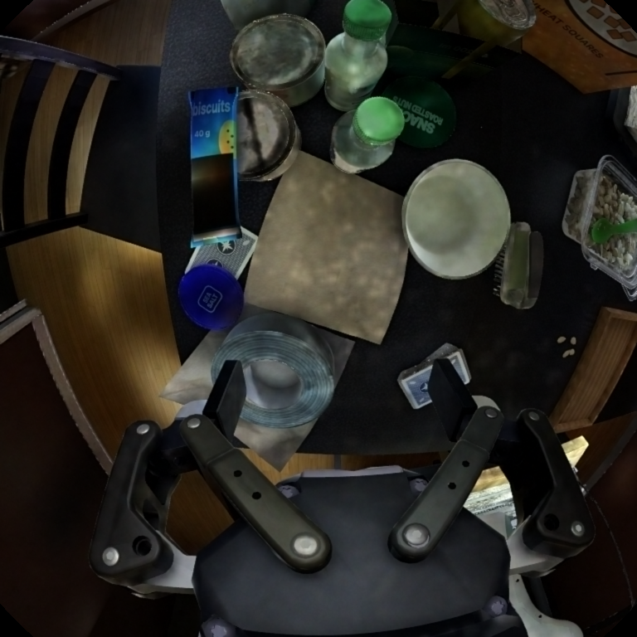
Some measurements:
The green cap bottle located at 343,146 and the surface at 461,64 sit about 17 centimetres from each other.
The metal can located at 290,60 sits 18 centimetres from the camera.
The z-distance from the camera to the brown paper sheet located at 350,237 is 31 centimetres.
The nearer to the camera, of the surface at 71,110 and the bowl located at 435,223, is the bowl located at 435,223.
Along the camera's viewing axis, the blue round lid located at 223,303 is 34 centimetres out.
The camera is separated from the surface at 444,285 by 34 centimetres.
